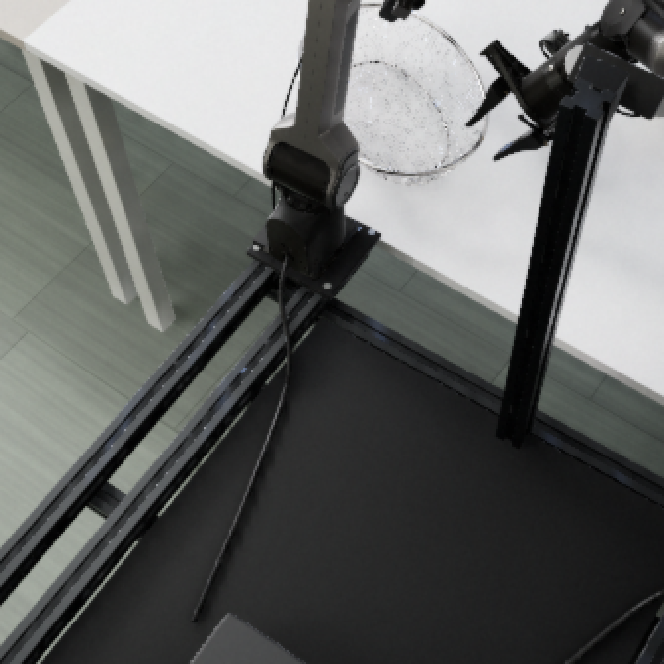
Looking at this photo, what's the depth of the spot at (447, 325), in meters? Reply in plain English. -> Roughly 2.16 m.
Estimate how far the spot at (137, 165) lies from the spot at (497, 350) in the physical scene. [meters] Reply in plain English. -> Estimated: 0.90 m.
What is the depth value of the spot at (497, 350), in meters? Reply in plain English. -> It's about 2.12 m away.
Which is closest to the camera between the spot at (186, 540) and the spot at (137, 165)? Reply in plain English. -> The spot at (186, 540).
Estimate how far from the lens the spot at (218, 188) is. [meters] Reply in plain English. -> Around 2.37 m.
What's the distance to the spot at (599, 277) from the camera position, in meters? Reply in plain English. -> It's about 1.30 m away.
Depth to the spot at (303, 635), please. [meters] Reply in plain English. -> It's roughly 1.10 m from the lens.
